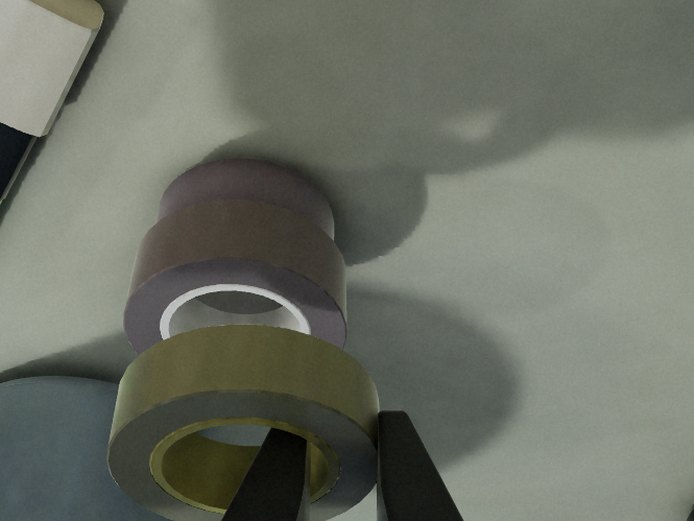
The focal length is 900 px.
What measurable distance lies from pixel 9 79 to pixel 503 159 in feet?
0.298

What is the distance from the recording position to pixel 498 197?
0.183 meters

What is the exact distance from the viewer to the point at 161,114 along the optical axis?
167 mm

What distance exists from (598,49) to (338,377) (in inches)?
3.11

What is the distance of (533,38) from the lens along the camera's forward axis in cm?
15.6

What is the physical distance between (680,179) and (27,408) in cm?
15.5

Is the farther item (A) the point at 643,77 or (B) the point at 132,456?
(A) the point at 643,77

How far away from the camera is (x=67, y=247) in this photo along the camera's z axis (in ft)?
0.635

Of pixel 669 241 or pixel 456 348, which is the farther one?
pixel 456 348

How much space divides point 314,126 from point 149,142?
1.25 inches

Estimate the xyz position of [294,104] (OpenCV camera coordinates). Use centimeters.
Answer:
(-1.0, -2.9, 16.6)

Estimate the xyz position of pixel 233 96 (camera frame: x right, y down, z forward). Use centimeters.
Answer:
(-2.1, -3.0, 16.4)

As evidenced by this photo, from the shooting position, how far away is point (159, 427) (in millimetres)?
116

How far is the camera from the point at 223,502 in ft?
0.437

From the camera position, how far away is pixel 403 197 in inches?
7.21

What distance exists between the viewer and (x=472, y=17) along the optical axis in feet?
0.500

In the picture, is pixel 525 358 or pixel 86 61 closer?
pixel 86 61

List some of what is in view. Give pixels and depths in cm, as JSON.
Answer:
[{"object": "tape roll", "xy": [212, 471], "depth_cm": 13.6}]
